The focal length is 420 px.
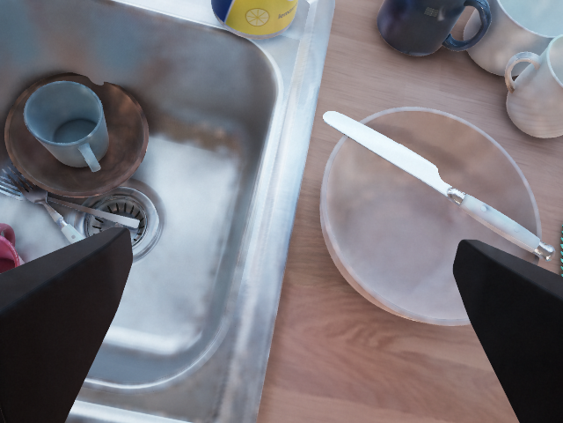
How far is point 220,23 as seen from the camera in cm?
48.8

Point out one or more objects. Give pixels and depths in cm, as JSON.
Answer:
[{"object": "dark blue mug", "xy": [431, 18], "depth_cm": 46.6}, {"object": "knife", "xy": [353, 128], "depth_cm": 36.7}, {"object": "white handled fork", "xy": [32, 196], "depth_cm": 57.3}, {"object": "grey blue mug", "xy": [61, 122], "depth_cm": 60.0}, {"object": "steel utensil", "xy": [127, 220], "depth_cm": 60.6}]

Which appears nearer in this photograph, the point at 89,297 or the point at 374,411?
the point at 89,297

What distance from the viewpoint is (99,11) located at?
496 millimetres

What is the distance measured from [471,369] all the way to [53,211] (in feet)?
1.751

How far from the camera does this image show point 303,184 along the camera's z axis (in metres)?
0.439

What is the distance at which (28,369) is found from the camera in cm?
7.1

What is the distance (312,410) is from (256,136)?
14.77 inches

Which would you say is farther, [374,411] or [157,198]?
[157,198]

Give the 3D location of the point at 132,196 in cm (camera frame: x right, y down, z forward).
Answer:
(-21.6, -2.1, 61.3)

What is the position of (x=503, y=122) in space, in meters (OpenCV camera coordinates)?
(0.266, -0.107, 0.505)

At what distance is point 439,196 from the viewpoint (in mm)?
438

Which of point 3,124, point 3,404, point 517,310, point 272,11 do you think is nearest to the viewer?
point 3,404

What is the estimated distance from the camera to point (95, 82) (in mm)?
609

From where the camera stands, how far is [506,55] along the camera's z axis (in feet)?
1.621

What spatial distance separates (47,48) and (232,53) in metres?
0.254

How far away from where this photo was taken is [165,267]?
57.5 centimetres

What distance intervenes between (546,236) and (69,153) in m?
0.576
